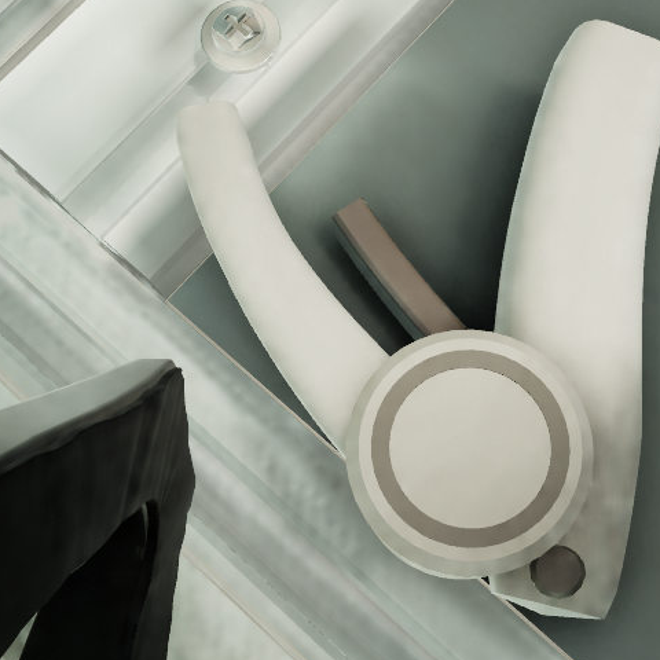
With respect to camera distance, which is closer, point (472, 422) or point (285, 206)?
point (472, 422)

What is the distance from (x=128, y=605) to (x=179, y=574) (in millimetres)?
58

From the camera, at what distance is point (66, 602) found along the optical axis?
77mm

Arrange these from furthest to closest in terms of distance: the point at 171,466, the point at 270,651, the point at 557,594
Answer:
the point at 270,651 > the point at 557,594 > the point at 171,466

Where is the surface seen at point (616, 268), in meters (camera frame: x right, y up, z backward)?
(0.032, 0.007, -0.112)

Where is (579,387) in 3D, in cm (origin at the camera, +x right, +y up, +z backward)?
(2.7, -0.6, -10.9)

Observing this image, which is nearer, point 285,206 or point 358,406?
point 358,406

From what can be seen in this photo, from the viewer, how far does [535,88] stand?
0.144m

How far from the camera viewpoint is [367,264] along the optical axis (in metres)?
0.130

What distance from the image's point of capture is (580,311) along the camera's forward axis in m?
0.111

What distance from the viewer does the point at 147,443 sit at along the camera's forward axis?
74 millimetres

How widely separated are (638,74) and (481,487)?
53 mm

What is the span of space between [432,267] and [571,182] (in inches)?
1.13

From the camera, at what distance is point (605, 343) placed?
0.359 ft

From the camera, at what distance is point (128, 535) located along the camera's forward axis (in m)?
0.079

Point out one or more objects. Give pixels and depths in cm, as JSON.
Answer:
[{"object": "off-white v-shaped gadget", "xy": [442, 429], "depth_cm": 10.3}]

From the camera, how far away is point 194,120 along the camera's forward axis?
11.7 cm
